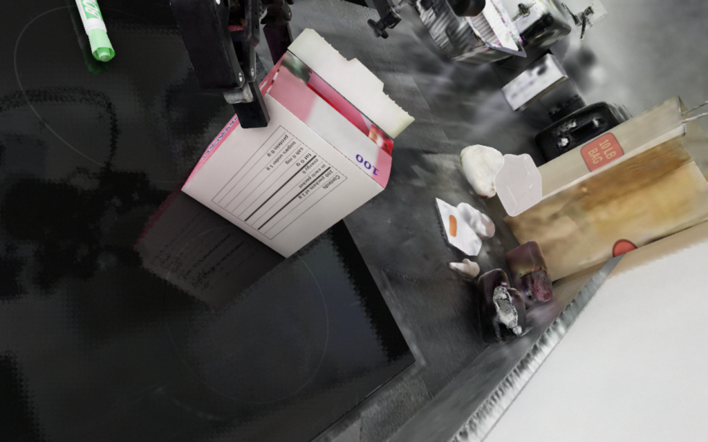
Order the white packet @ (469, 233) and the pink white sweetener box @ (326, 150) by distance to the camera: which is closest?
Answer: pink white sweetener box
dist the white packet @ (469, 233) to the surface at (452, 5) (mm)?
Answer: 331
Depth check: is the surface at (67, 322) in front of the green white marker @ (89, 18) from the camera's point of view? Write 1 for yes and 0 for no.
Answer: 1
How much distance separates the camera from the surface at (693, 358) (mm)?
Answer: 364
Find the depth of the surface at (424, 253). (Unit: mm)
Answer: 662
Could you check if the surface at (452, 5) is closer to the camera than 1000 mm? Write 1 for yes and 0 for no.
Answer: 1
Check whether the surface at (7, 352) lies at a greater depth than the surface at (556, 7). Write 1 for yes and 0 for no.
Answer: 0
